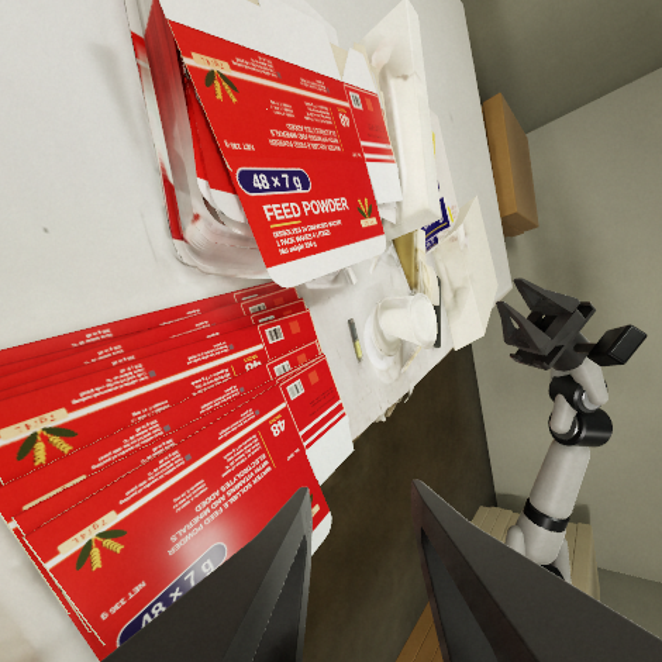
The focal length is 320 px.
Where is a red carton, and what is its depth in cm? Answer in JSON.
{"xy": [80, 409], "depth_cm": 24.4}
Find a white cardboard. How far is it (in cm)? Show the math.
Location: (462, 285)
Endpoints: (454, 225), (481, 337)
Apparent span = √((481 − 454)² + (337 − 225)²) = 115 px
Physical span ≈ 28.2 cm
Distance from the camera = focal length × physical span ÷ apparent span = 320 × 28.2 ÷ 115 = 78.5 cm
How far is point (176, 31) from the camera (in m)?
0.24
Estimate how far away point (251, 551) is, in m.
0.07
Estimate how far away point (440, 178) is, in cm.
77.1
